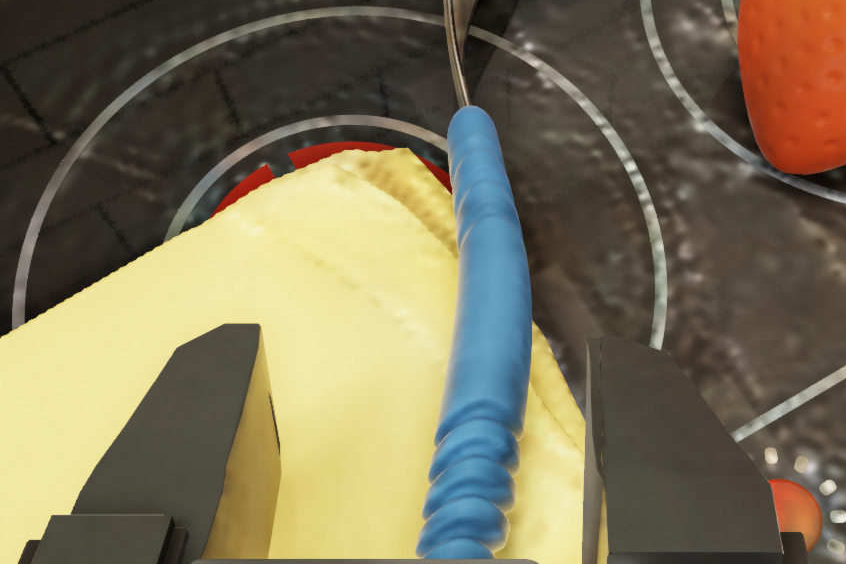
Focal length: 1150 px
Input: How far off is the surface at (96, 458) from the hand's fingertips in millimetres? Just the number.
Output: 59
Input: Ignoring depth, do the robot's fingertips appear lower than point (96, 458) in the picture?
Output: No.
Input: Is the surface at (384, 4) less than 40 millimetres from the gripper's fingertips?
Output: No.
